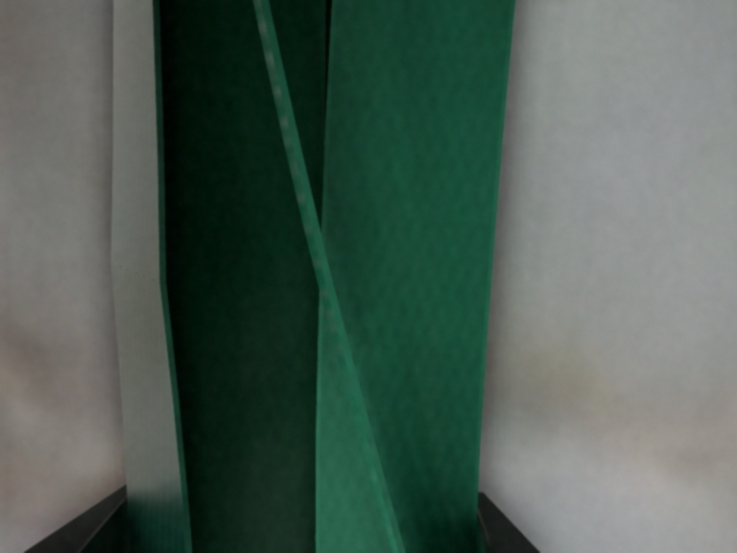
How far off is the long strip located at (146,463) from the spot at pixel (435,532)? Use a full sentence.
The distance separating the spot at pixel (435,532) and the long strip located at (146,463) is roughly 2.9 cm.
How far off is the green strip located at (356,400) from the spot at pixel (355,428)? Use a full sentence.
The distance separating the spot at pixel (355,428) and the green strip located at (356,400) is roughly 2.2 cm.
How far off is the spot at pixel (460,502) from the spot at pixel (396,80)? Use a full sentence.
The distance separating the spot at pixel (396,80) and the spot at pixel (460,502) is roughly 4.2 cm.
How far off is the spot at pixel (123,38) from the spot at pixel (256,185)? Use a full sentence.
The distance separating the spot at pixel (256,185) and the spot at pixel (123,38) is roughly 1.7 cm.
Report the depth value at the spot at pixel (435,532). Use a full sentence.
The range from the camera to the spot at pixel (435,532) is 7.6 cm.
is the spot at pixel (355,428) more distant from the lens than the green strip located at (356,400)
yes
